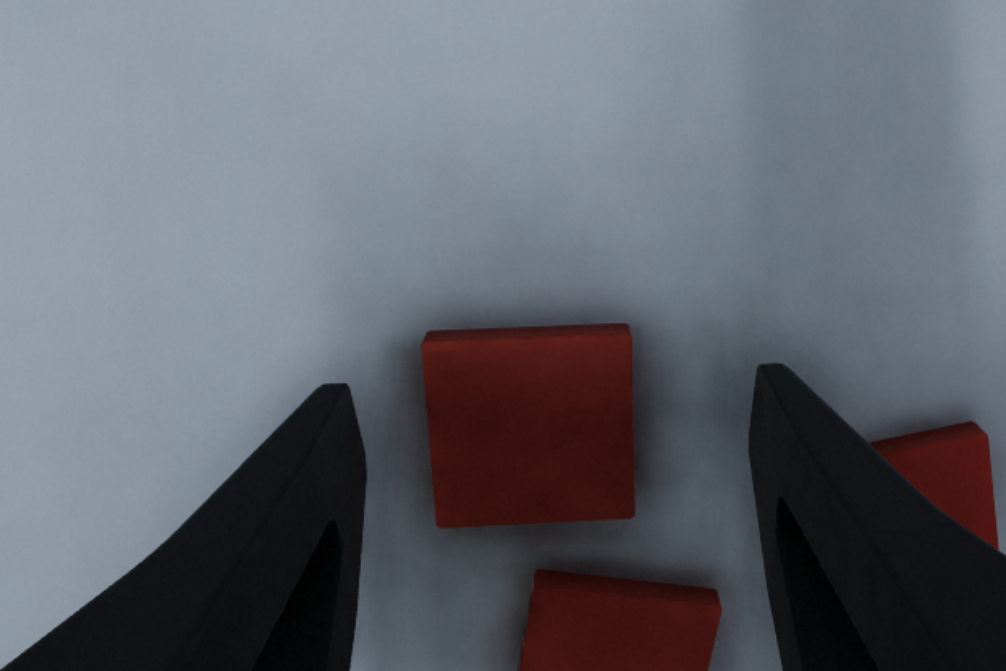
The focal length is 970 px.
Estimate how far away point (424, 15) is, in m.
0.111
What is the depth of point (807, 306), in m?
0.124
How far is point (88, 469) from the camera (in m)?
0.124
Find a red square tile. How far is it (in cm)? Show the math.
Position in the image: (508, 400)
Edges: (428, 429), (633, 421)
Size in the image = √((633 - 428)² + (429 - 421)²) = 205 px
Physical size ≈ 2.6 cm
Distance = focal length × physical size / size in the image = 970 × 2.6 / 205 = 12.3 cm
